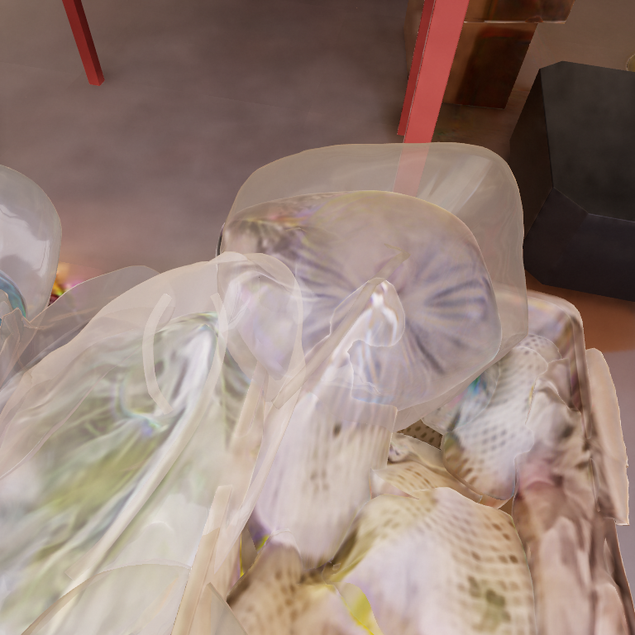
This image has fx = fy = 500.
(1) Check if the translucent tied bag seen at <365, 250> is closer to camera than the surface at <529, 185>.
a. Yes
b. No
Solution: a
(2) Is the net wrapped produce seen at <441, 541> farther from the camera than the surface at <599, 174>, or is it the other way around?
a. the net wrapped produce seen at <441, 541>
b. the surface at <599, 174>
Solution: b
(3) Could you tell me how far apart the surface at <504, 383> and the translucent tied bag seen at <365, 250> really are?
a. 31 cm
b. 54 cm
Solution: a
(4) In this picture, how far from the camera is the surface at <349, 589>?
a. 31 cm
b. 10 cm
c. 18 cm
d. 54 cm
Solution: d
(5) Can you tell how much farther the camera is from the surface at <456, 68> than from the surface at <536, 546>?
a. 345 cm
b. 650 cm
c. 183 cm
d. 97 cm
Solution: d
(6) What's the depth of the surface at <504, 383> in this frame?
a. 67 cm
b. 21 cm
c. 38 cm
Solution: a
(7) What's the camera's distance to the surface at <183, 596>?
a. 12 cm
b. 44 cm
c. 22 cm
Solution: b
